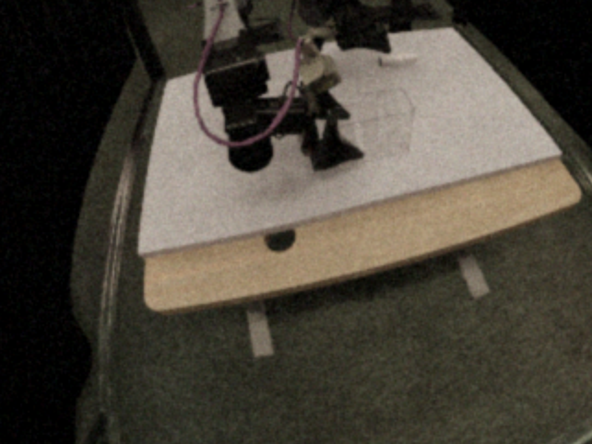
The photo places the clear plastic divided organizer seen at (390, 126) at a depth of 49.5 cm.
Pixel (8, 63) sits 90.1 cm from the camera.
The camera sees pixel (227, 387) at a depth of 99.7 cm.
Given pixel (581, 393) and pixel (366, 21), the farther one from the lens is pixel (581, 393).
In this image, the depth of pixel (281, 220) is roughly 53.5 cm.
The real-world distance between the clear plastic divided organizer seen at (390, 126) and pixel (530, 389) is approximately 93.4 cm.
